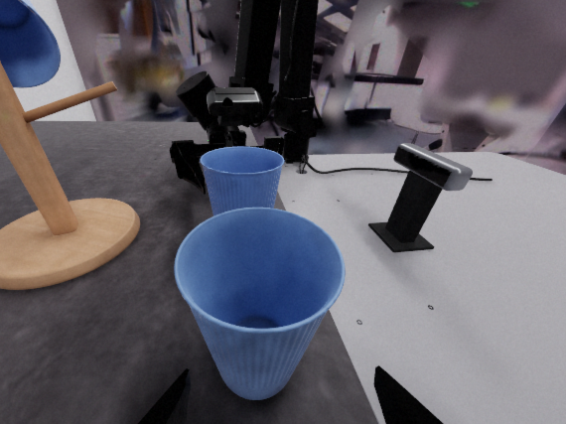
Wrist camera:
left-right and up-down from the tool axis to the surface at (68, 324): Left 6.9 inches; down 1.3 inches
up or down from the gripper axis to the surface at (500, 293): Down
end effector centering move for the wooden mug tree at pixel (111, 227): Left 7.6 inches; up 0.9 inches
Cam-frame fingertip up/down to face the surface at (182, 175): Up
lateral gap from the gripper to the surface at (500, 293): Right 9.8 inches
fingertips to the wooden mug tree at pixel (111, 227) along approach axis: 7.2 inches
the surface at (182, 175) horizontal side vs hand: Left
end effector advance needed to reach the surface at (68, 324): 3.2 inches
